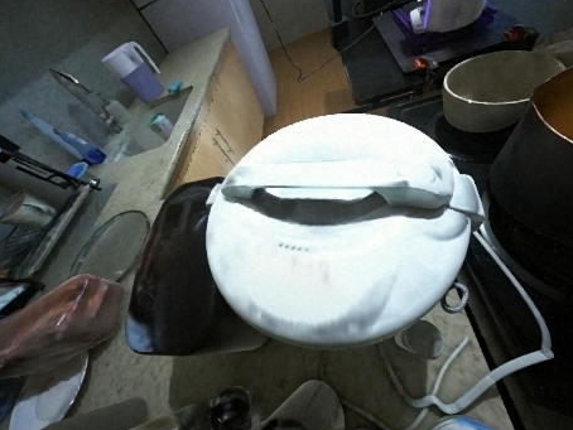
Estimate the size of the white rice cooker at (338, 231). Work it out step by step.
Physical size ≈ 23.0 cm
Edge pixels: (212, 274), (475, 186)
Apparent size = √((475 − 212)² + (274 − 186)²) = 277 px
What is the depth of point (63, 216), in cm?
77.6
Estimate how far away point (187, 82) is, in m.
1.23
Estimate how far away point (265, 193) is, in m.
0.22
